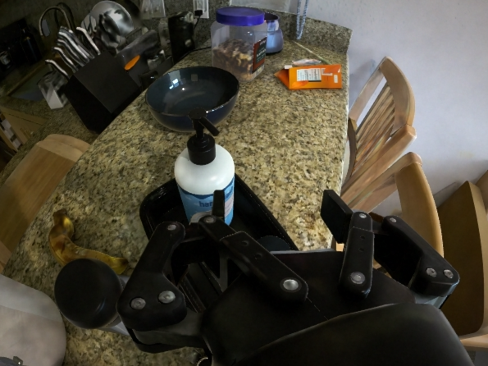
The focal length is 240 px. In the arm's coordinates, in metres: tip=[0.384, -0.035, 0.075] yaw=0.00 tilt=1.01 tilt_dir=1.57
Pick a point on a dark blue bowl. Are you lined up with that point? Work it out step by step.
Dark blue bowl: pixel (166, 96)
Going straight down, the gripper lands at: (259, 240)
Gap right in the picture ~ -0.165 m
Gap up in the picture ~ 0.351 m
Picture right, in the arm's axes = (cos(yaw), sin(yaw)) = (cos(0.00), sin(0.00)) = (1.000, 0.000)
Picture up, in the arm's axes = (-sin(yaw), cos(yaw)) = (0.000, 1.000)
Move = gap right * picture right + gap up * picture up = -0.165 * (1.000, 0.000) + 0.351 * (0.000, 1.000) = (-0.165, 0.351) m
New position = tip + move = (0.384, -0.035) + (-0.165, 0.351) = (0.219, 0.316) m
Length of the move = sqrt((-0.165)**2 + 0.351**2) = 0.388 m
Lined up (within 0.02 m)? 0.388 >= 0.02, so no
